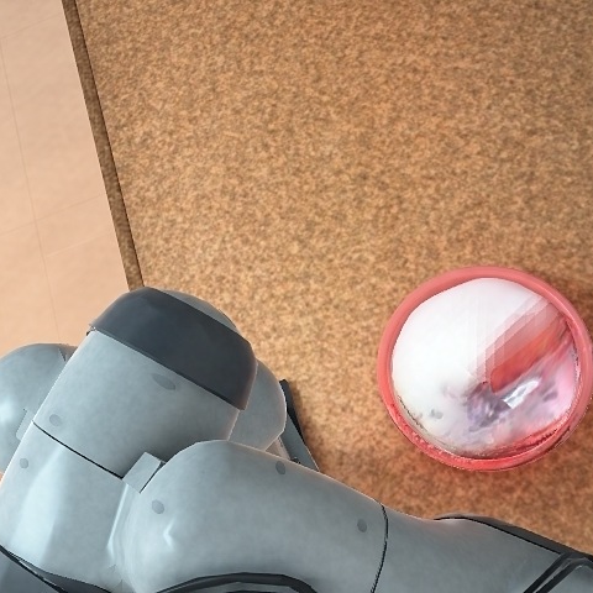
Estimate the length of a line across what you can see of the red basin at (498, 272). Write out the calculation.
True size ≈ 25.3 cm
Opposite edges: (486, 265), (486, 471)
Size in the image = 471 - 265 = 206 px
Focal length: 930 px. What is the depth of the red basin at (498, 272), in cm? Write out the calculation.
Distance = focal length × true size / size in the image = 930 × 25.3 / 206 = 114.2 cm
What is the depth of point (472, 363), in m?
1.106
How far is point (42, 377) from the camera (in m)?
0.596
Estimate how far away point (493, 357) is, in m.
1.102
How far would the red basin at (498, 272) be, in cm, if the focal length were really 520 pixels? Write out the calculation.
Distance = focal length × true size / size in the image = 520 × 25.3 / 206 = 63.9 cm
